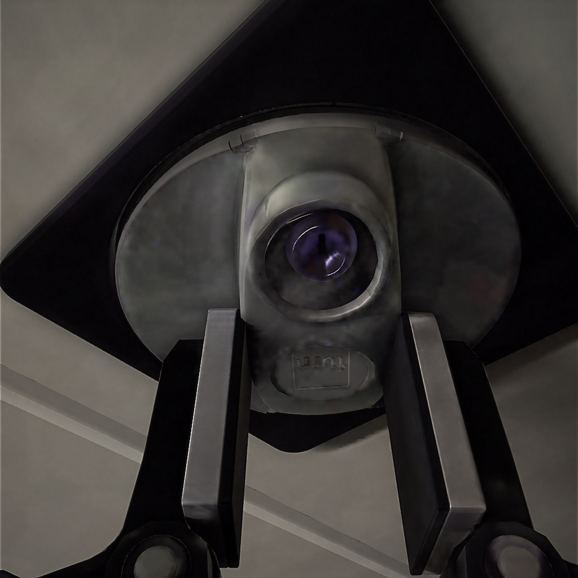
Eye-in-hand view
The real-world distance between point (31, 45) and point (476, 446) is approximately eight centimetres.
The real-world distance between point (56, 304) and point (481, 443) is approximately eight centimetres.
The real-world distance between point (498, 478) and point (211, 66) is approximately seven centimetres.
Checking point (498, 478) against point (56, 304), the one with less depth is point (498, 478).
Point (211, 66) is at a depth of eight centimetres.
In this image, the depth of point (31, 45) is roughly eight centimetres.
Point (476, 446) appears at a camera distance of eight centimetres.
